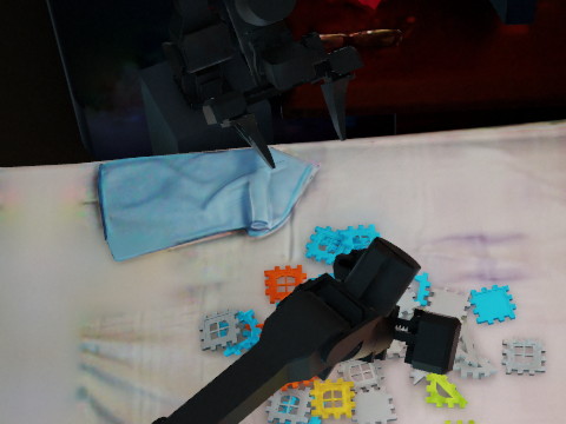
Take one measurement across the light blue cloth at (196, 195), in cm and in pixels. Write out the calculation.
Real span ≈ 28.4 cm
Endpoints: (101, 213), (313, 175)
Span in pixels = √((313 − 101)² + (213 − 175)²) = 215 px
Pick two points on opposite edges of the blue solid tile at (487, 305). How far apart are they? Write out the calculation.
Real span ≈ 5.3 cm
Endpoints: (472, 309), (512, 299)
Span in pixels = √((512 − 472)² + (309 − 299)²) = 41 px
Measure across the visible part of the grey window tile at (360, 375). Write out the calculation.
Real span ≈ 4.8 cm
Endpoints: (342, 379), (380, 372)
Span in pixels = √((380 − 342)² + (379 − 372)²) = 39 px
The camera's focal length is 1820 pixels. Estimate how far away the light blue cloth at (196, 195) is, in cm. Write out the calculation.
Depth = focal length × real span ÷ span in pixels = 1820 × 28.4 ÷ 215 = 240.4 cm
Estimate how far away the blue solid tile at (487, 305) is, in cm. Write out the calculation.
Depth = focal length × real span ÷ span in pixels = 1820 × 5.3 ÷ 41 = 235.3 cm
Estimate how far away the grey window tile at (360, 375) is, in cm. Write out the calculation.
Depth = focal length × real span ÷ span in pixels = 1820 × 4.8 ÷ 39 = 224.0 cm
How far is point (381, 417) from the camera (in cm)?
221.7
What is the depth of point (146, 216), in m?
2.40
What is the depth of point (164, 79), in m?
2.54
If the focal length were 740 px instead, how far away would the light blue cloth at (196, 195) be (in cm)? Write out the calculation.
Depth = focal length × real span ÷ span in pixels = 740 × 28.4 ÷ 215 = 97.7 cm
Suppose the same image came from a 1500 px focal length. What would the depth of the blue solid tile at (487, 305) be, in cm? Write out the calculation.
Depth = focal length × real span ÷ span in pixels = 1500 × 5.3 ÷ 41 = 193.9 cm
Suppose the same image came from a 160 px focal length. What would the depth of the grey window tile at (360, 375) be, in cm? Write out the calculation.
Depth = focal length × real span ÷ span in pixels = 160 × 4.8 ÷ 39 = 19.7 cm
